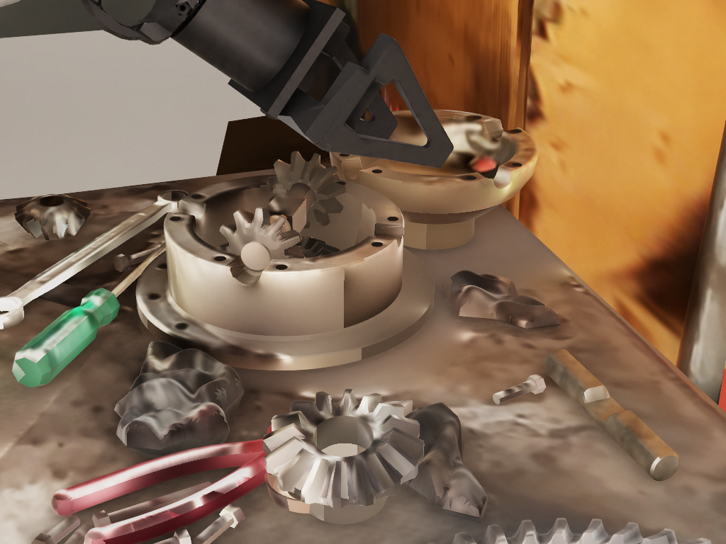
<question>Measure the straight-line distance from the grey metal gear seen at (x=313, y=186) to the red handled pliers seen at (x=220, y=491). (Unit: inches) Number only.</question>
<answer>11.4</answer>
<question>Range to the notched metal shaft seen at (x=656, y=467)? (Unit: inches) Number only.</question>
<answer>29.0</answer>
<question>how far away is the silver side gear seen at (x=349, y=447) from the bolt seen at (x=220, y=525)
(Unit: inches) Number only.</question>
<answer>3.4</answer>
